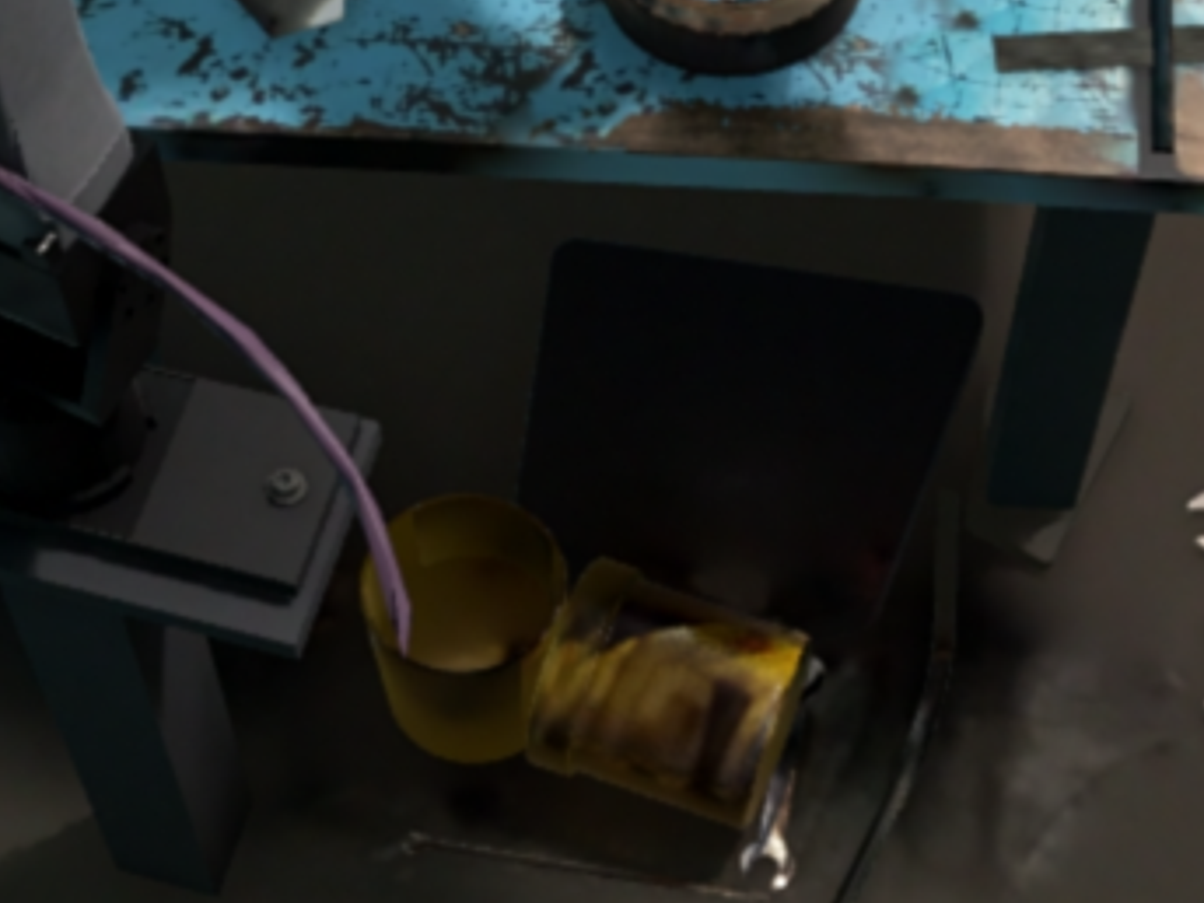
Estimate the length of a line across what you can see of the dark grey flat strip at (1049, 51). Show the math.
True size ≈ 6.1 cm
Edge pixels: (994, 54), (1150, 46)
Size in pixels = √((1150 − 994)² + (54 − 46)²) = 156 px
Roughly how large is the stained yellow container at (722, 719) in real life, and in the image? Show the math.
True size ≈ 11.7 cm
Edge pixels: (549, 654), (787, 733)
Size in pixels = √((787 − 549)² + (733 − 654)²) = 251 px
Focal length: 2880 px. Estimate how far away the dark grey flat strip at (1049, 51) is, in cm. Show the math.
Distance = focal length × true size / size in pixels = 2880 × 6.1 / 156 = 112.6 cm
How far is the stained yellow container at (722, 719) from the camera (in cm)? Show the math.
Distance = focal length × true size / size in pixels = 2880 × 11.7 / 251 = 134.2 cm
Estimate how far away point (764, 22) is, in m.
1.11
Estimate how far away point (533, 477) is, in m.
1.43
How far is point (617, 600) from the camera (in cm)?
132.6
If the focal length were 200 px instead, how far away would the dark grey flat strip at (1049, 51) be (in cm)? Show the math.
Distance = focal length × true size / size in pixels = 200 × 6.1 / 156 = 7.8 cm
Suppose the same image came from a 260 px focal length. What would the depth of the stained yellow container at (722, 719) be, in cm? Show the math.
Distance = focal length × true size / size in pixels = 260 × 11.7 / 251 = 12.1 cm
